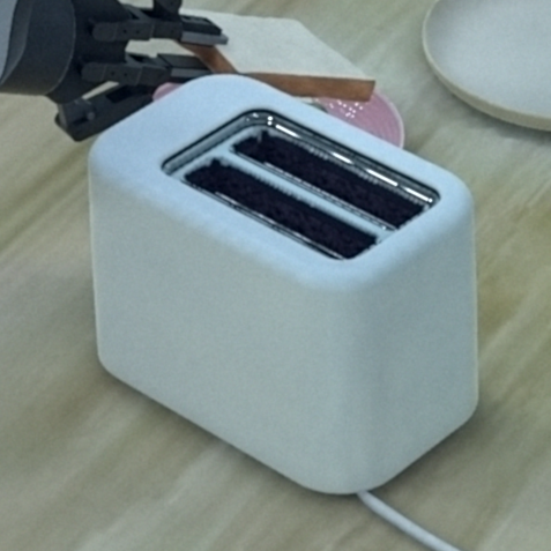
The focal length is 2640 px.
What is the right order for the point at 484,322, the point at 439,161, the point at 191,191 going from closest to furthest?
the point at 191,191 < the point at 484,322 < the point at 439,161

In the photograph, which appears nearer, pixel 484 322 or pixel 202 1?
pixel 484 322

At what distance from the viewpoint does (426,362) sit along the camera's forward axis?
1509 millimetres

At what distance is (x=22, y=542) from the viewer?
150.7cm

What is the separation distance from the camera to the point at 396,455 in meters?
1.523

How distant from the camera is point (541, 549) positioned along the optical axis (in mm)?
1488

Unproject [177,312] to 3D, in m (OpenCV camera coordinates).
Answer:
(-0.057, 0.021, 1.535)

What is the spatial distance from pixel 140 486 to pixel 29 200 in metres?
0.308

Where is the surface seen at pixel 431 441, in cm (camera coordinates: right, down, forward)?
(9.1, 9.7, 154.6)

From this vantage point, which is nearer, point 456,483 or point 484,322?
point 456,483

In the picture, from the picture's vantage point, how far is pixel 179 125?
5.115 ft

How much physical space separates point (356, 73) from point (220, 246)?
0.275m

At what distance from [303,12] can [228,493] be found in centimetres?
54.1

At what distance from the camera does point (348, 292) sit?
1439mm

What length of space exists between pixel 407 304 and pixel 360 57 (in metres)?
0.475

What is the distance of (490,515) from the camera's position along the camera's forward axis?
151.2 centimetres

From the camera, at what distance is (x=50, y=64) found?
5.217 feet
